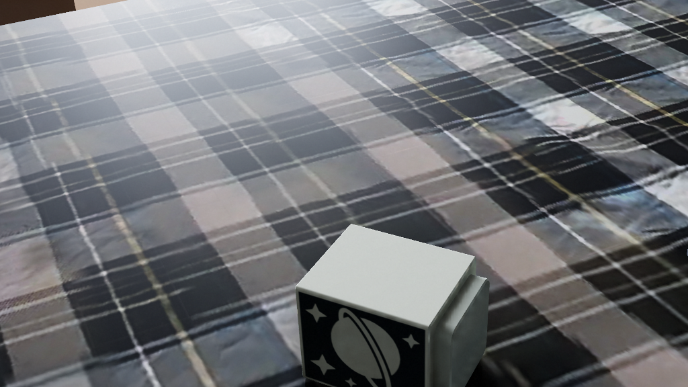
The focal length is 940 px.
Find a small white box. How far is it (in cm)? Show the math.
Position in the image: (439, 320)
Endpoints: (296, 305), (488, 305)
Span in pixels = 488 - 296 = 192 px
True span ≈ 4.9 cm
Distance from the camera = focal length · true span / span in pixels = 940 · 4.9 / 192 = 24.0 cm
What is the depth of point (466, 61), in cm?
41.5
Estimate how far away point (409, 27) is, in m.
0.449
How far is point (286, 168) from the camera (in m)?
0.344
